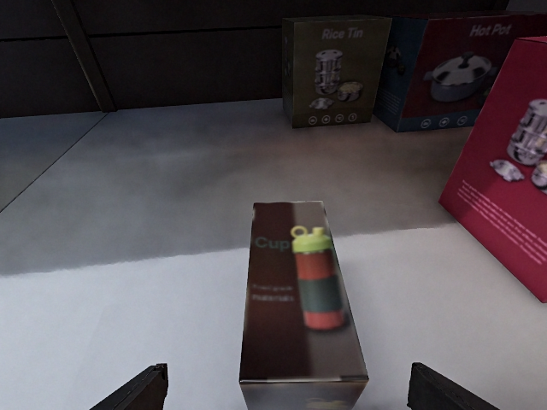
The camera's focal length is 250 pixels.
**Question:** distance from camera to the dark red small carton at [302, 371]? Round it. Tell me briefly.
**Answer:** Approximately 9 centimetres.

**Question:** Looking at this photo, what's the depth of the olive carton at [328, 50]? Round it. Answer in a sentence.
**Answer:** It's roughly 40 centimetres from the lens.

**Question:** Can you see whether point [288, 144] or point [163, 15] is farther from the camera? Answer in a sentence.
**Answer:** Point [163, 15] is more distant.

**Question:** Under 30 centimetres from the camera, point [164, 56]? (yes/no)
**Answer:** No.

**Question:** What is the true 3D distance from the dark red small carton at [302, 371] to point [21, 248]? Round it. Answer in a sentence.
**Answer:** They're about 31 centimetres apart.

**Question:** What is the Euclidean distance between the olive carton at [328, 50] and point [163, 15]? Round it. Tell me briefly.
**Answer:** Around 34 centimetres.

